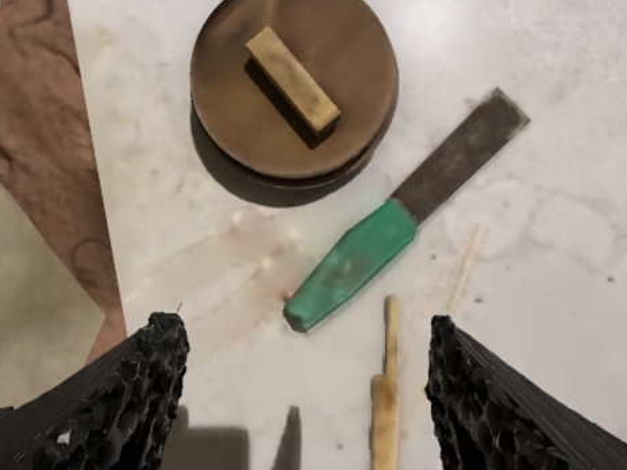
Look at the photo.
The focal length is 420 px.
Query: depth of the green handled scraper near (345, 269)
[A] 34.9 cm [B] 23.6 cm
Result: B
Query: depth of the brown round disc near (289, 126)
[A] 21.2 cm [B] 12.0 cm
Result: A
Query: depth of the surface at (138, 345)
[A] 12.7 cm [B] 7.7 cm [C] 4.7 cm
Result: B
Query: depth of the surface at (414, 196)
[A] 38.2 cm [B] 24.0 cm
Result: B
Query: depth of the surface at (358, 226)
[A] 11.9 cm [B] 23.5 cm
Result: B
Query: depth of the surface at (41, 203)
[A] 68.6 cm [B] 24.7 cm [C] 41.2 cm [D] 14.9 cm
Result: C
